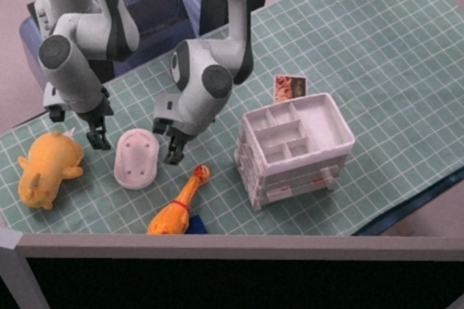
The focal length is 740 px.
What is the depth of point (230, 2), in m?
1.590
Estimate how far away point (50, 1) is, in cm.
184.2
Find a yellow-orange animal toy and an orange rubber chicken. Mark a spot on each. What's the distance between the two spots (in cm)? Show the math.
Yellow-orange animal toy: pixel (55, 159), depth ≈ 172.6 cm
Orange rubber chicken: pixel (162, 224), depth ≈ 165.8 cm
Difference in the image plane ≈ 29.2 cm
Depth difference = 172.6 - 165.8 = 6.8 cm
Straight-line distance = √(difference in the image plane² + depth difference²) = √(29.2² + 6.8²) = 30.0 cm
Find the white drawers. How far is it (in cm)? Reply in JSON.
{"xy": [315, 132], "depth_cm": 169.4}
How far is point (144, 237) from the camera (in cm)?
68.3
